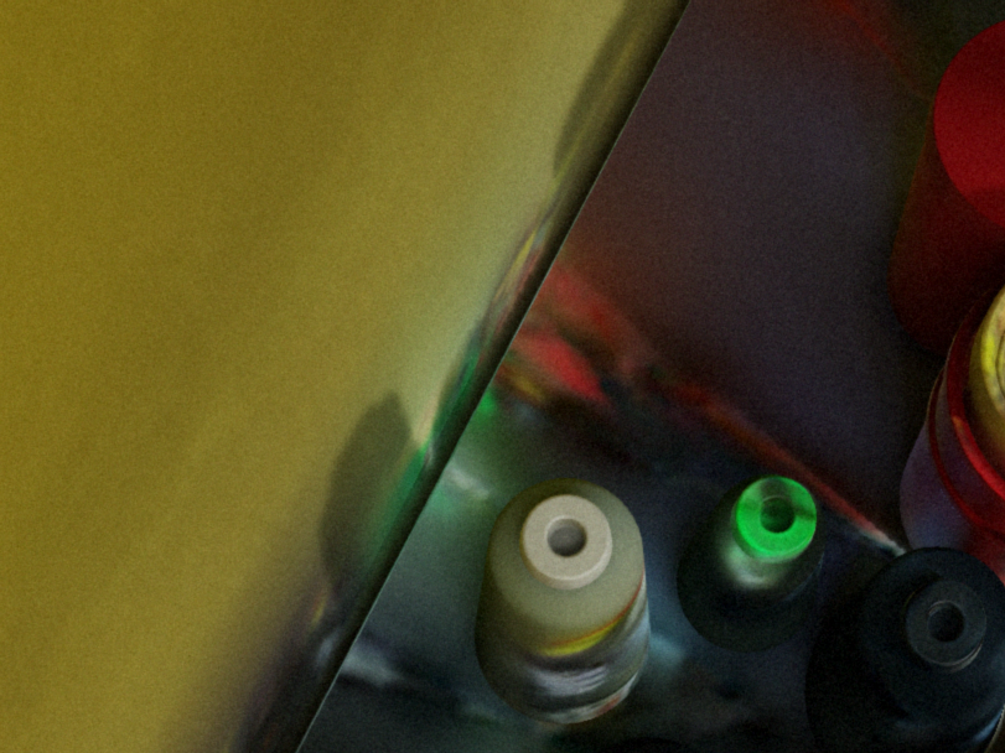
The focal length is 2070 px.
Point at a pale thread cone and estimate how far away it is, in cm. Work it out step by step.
Pixel: (553, 614)
Endpoints: (479, 600), (648, 600)
Apparent size = 648 - 479 = 169 px
Physical size ≈ 4.3 cm
Depth = focal length × physical size / apparent size = 2070 × 4.3 / 169 = 52.7 cm
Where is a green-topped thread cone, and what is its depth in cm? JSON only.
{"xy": [762, 588], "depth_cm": 54.8}
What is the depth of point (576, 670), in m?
0.54
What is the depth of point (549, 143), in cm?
59.2
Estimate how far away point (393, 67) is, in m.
0.41
